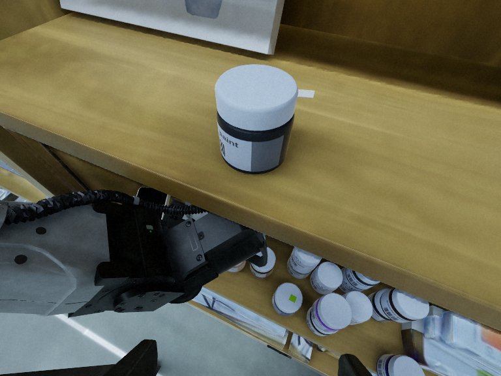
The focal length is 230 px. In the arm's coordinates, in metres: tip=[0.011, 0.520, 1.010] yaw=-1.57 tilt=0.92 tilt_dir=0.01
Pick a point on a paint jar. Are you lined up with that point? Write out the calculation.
Paint jar: at (316, 320)
Going straight down, the gripper lands at: (244, 352)
Error right in the picture ≈ 0.104 m
Error up in the picture ≈ 0.048 m
Picture right, in the arm's axes = (cos(yaw), sin(yaw)) = (cos(-1.57), sin(-1.57)) = (0.001, -1.000)
Picture up, in the arm's axes = (-sin(yaw), cos(yaw)) = (1.000, 0.001)
Move = error right × picture right + error up × picture up = 0.104 × (0.001, -1.000) + 0.048 × (1.000, 0.001) = (0.048, -0.104) m
Target = tip + move = (0.011, 0.520) + (0.048, -0.104) = (0.059, 0.416) m
Length of the move = √(0.048² + (-0.104)²) = 0.115 m
Lined up (within 0.02 m)? 0.115 ≥ 0.02, so no
